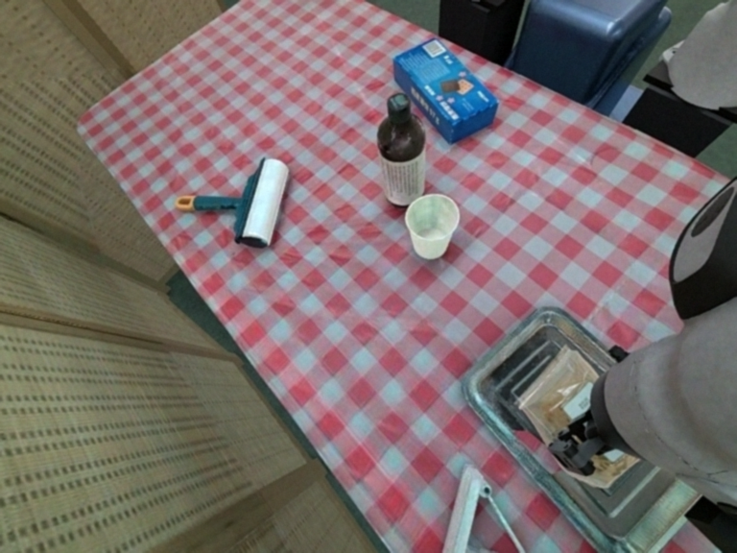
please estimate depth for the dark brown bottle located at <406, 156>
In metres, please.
It's 0.424 m away.
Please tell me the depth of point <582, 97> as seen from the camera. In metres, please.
Depth: 0.721 m.
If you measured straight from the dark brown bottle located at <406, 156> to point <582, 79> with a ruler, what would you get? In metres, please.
About 0.555 m.
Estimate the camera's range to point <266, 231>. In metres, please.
Somewhere near 0.533 m.
